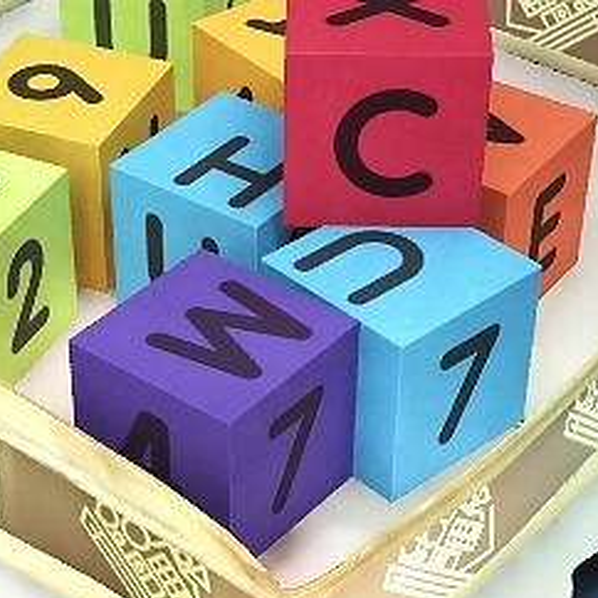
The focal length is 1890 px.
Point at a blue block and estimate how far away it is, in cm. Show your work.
Pixel: (478, 364)
Edge pixels: (380, 227), (481, 444)
Apparent span = √((481 − 380)² + (444 − 227)²) = 239 px
Physical span ≈ 6.2 cm
Distance = focal length × physical span / apparent span = 1890 × 6.2 / 239 = 49.0 cm
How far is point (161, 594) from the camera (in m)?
0.428
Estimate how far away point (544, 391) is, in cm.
51.1
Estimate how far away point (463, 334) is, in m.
0.461
